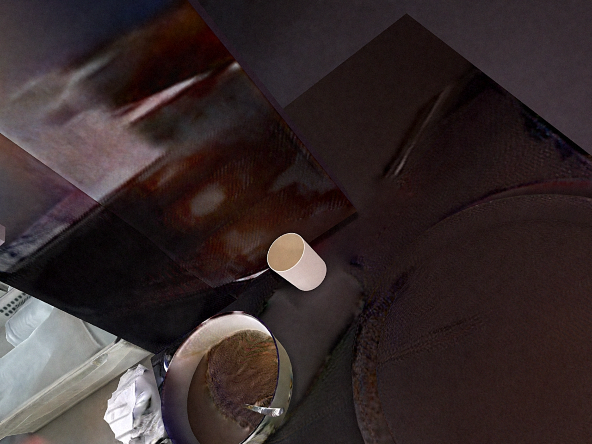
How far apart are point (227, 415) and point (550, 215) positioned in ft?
1.61

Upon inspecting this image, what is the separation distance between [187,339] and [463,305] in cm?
38.6

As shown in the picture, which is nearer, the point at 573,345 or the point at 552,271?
the point at 573,345

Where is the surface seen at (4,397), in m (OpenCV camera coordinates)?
(-0.513, 0.309, 0.915)

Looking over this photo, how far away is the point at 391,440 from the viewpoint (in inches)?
23.74

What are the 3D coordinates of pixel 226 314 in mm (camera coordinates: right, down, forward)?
(-99, 131, 737)

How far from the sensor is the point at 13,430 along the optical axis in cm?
94.2

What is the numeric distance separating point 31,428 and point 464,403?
2.663 ft

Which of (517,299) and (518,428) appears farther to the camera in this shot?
(517,299)

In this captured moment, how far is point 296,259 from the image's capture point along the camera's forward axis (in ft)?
2.63

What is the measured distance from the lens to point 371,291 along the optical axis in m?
0.70

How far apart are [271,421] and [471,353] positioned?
25.5cm

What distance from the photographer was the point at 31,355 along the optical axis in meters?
0.90

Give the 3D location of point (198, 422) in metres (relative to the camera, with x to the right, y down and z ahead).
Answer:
(-0.135, 0.277, 0.719)

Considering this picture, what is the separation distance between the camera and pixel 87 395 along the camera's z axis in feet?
3.18

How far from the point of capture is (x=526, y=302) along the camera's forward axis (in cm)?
60.5

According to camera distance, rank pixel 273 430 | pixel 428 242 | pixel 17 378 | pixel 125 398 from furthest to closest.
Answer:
pixel 17 378
pixel 125 398
pixel 428 242
pixel 273 430

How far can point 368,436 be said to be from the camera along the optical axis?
0.61 metres

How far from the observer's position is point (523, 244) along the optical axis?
64.2 cm

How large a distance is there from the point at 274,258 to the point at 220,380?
0.616ft

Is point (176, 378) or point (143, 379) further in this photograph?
point (143, 379)

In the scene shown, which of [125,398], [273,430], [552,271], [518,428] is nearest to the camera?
[518,428]

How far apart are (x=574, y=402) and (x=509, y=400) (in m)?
0.06
